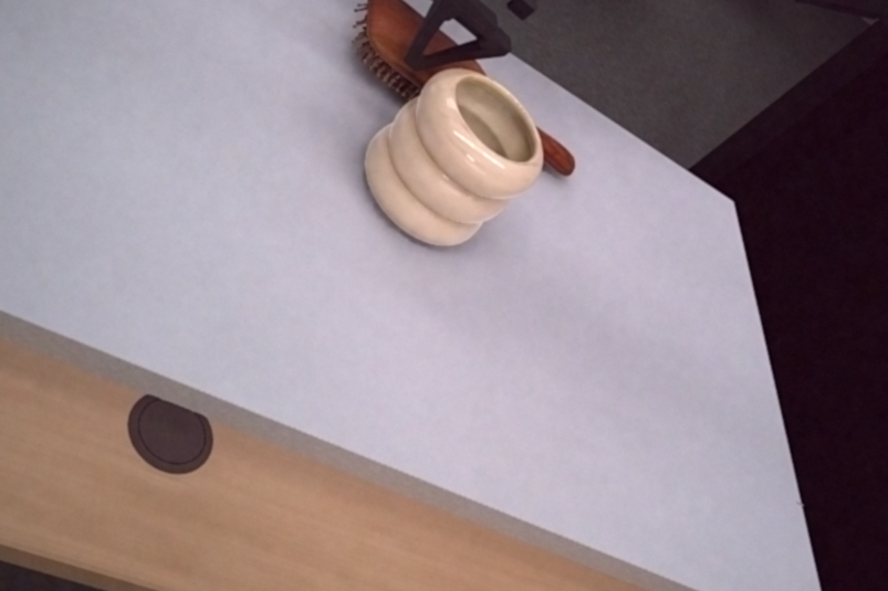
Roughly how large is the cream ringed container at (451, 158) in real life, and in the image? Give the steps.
Real size ≈ 12.8 cm
Edges: (392, 220), (515, 98)
Size in pixels = sqrt((515 - 392)^2 + (220 - 98)^2) = 173 px
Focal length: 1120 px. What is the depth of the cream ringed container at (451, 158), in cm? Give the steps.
Distance from the camera = focal length * real size / size in pixels = 1120 * 12.8 / 173 = 82.9 cm
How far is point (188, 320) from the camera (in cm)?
63.8
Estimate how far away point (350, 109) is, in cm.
85.3
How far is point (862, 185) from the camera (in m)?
2.43
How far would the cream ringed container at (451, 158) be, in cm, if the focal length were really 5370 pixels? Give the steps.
Distance from the camera = focal length * real size / size in pixels = 5370 * 12.8 / 173 = 397.3 cm
